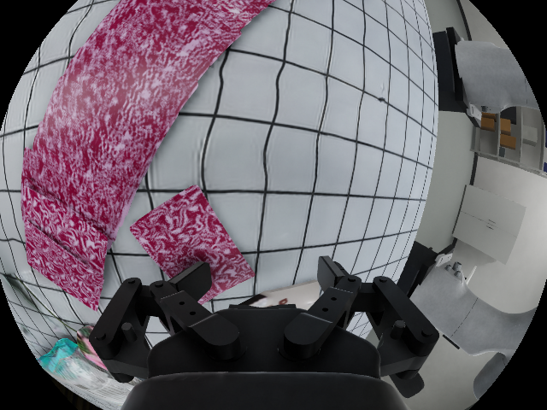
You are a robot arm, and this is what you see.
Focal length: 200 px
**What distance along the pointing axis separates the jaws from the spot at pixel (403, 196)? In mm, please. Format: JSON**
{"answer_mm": 51}

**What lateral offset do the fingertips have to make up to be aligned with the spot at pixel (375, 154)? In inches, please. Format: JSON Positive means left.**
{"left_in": -4.2}

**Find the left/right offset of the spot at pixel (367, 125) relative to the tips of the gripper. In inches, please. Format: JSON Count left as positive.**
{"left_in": -3.6}

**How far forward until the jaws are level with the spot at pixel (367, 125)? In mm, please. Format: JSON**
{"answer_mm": 11}

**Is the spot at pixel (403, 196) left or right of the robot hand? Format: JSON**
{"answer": "right"}

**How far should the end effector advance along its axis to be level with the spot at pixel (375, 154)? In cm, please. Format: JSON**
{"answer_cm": 2.1}

